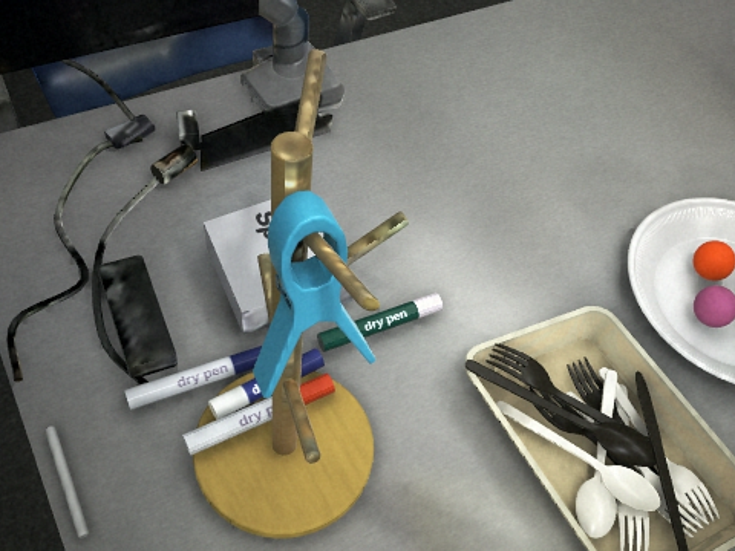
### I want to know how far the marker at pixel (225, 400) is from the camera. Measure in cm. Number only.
64.8

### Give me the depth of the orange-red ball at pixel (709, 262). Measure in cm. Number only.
77.5

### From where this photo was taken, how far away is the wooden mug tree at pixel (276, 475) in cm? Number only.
63.3

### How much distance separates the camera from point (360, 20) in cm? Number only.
119.2

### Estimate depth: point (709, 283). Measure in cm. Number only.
80.0

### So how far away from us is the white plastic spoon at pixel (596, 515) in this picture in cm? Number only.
62.9

